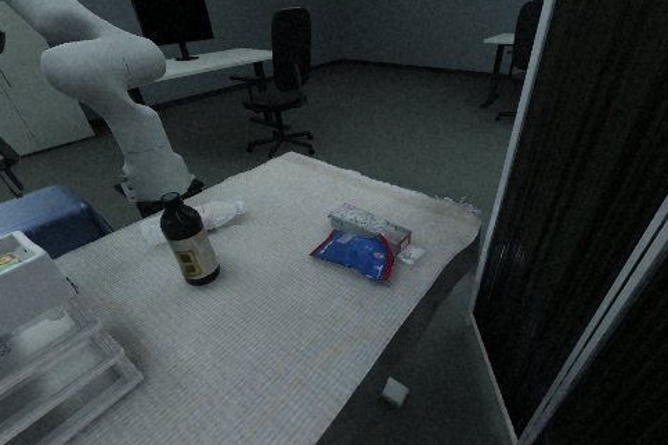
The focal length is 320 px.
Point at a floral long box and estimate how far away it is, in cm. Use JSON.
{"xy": [365, 220], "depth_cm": 73.6}
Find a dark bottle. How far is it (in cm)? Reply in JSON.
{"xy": [192, 248], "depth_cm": 57.6}
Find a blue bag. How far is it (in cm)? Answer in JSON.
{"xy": [339, 243], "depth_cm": 68.7}
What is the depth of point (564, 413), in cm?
69.4
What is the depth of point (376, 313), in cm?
56.9
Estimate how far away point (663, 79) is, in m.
0.464
